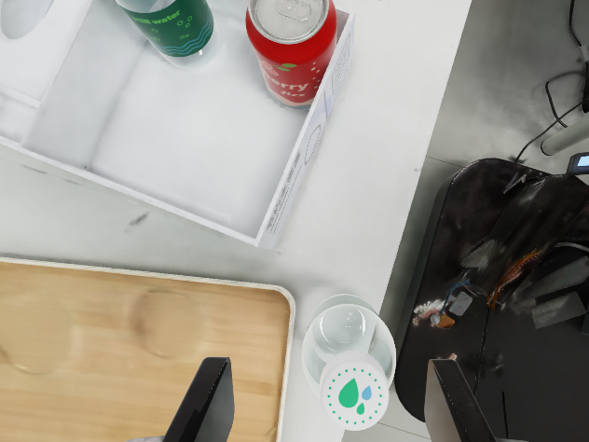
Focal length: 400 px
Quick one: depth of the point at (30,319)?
38.8 cm

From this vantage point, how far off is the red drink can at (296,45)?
27.2 cm

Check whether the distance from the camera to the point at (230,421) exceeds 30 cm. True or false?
false

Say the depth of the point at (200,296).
37.3 cm

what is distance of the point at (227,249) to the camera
38.1 cm

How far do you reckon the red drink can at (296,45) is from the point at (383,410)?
22.9 cm

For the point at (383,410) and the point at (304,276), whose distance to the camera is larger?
the point at (304,276)

